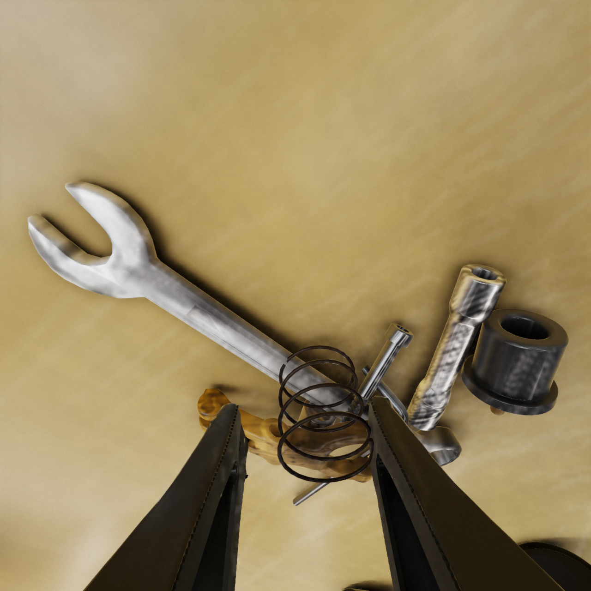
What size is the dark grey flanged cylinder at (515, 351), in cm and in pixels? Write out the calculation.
Actual span ≈ 3.4 cm
Opposite edges: (503, 414), (524, 310)
Span in the image = √((524 − 503)² + (414 − 310)²) = 106 px
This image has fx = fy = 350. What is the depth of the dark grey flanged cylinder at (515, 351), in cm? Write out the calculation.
Depth = focal length × actual span / span in the image = 350 × 3.4 / 106 = 11.2 cm
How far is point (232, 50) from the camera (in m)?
0.08
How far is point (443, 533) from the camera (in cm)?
5.5
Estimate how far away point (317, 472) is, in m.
0.17
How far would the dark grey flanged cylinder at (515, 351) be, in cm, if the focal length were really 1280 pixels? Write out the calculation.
Depth = focal length × actual span / span in the image = 1280 × 3.4 / 106 = 41.1 cm
